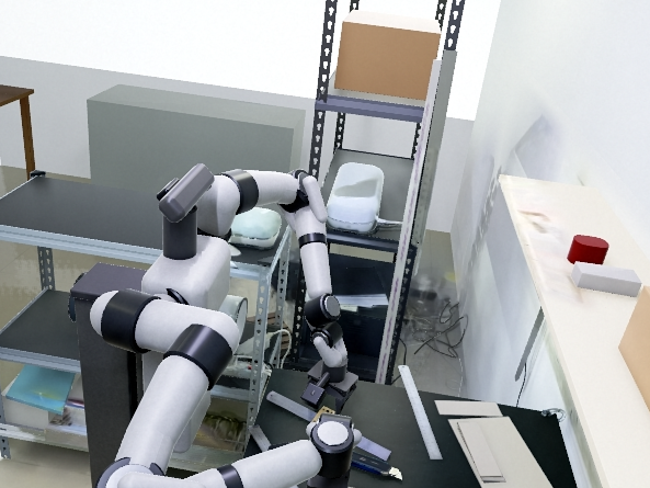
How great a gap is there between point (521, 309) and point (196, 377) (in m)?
1.563

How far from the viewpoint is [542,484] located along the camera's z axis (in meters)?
1.342

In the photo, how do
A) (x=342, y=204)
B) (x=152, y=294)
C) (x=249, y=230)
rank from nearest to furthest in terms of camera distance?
(x=152, y=294) → (x=249, y=230) → (x=342, y=204)

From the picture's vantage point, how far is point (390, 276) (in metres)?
2.682

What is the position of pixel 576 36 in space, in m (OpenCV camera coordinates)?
(0.817, -0.674, 2.021)

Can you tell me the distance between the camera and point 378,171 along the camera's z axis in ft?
8.116

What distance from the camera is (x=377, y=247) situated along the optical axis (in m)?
2.128

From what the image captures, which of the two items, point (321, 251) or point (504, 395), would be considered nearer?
point (321, 251)

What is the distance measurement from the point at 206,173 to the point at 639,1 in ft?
3.801

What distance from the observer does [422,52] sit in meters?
1.920

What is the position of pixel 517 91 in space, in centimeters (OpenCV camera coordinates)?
(87.9, -69.4, 282.7)

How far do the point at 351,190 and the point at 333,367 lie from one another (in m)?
1.016

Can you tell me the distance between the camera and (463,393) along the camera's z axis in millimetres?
2890

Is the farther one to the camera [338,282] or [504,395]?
[338,282]

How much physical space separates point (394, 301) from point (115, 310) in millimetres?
1358

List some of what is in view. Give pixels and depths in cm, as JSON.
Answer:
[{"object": "white rounded appliance", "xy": [358, 199], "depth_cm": 218.8}, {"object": "large off-white cardboard sheet", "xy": [515, 466], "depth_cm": 138.0}, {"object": "light grey box", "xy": [582, 280], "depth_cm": 110.1}]

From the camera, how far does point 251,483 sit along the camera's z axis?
812 millimetres

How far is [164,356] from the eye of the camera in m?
0.914
